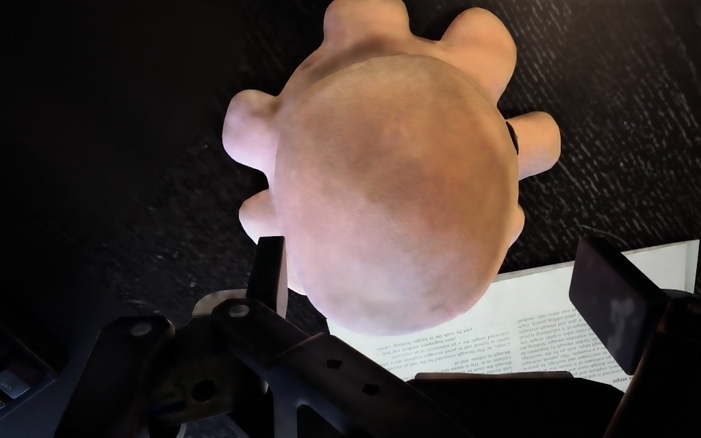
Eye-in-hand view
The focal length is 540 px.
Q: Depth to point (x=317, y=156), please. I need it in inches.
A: Its depth is about 7.8 inches.
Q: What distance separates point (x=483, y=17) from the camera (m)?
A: The camera is 0.252 metres from point (x=483, y=17).
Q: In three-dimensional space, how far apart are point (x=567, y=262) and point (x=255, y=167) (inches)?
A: Best guess: 7.5 inches.
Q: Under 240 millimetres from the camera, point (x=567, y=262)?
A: no
